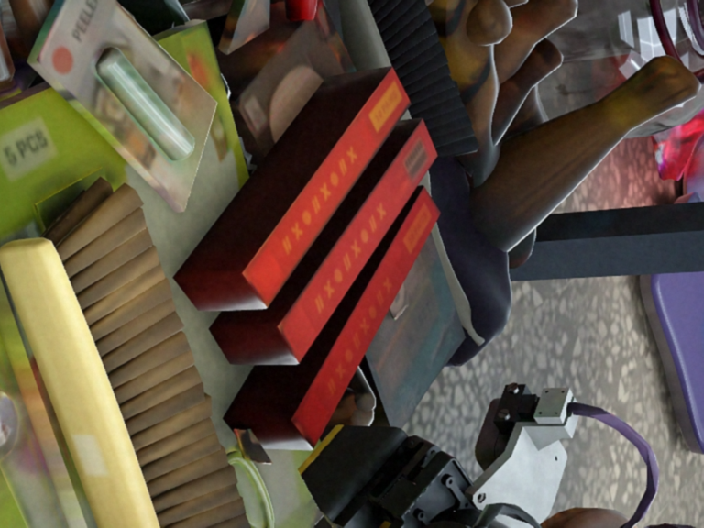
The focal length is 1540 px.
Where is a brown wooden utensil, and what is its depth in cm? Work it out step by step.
Position in the image: (530, 164)
Edge pixels: (473, 222), (673, 57)
Size in the image = sqrt((673 - 473)**2 + (222 - 57)**2) = 259 px
True size ~ 19.9 cm
Depth = focal length * true size / size in the image = 1540 * 19.9 / 259 = 118.3 cm
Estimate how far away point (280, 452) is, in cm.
95.5
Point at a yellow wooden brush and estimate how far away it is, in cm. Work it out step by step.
Position in the image: (100, 382)
Edge pixels: (49, 395), (189, 347)
Size in the image = sqrt((189 - 49)**2 + (395 - 347)**2) = 148 px
True size ~ 8.3 cm
Depth = focal length * true size / size in the image = 1540 * 8.3 / 148 = 86.4 cm
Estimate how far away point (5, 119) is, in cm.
79.5
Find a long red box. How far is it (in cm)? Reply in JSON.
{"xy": [261, 215], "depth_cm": 89.7}
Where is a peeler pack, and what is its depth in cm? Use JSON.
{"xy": [105, 78], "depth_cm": 84.0}
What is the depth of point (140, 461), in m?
0.816
